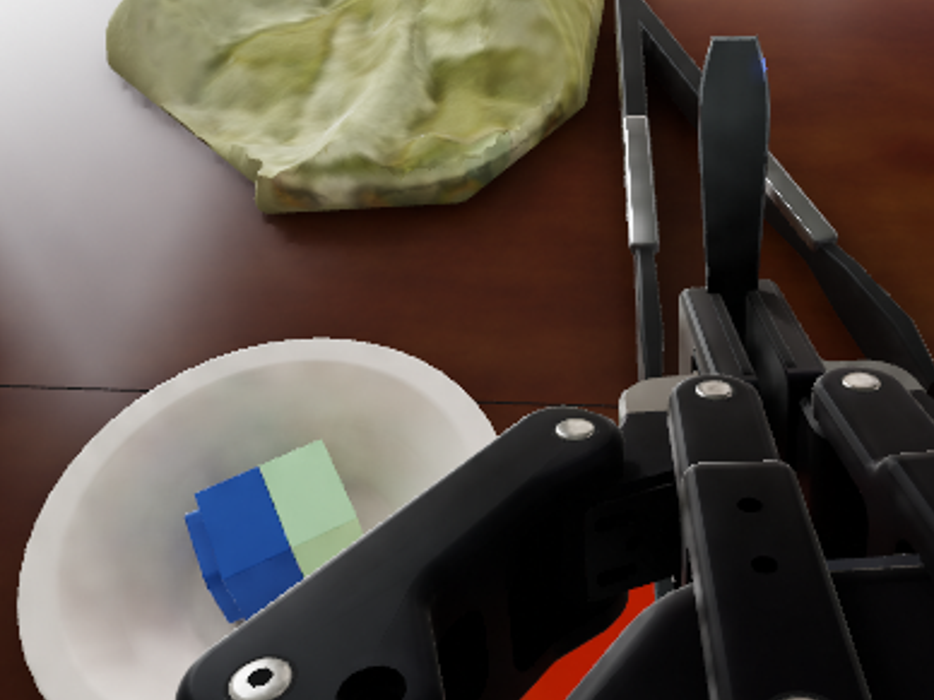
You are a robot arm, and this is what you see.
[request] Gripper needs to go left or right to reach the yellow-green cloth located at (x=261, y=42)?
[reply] Left.
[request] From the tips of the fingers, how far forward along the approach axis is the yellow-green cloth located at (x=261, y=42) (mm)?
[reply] 346 mm.
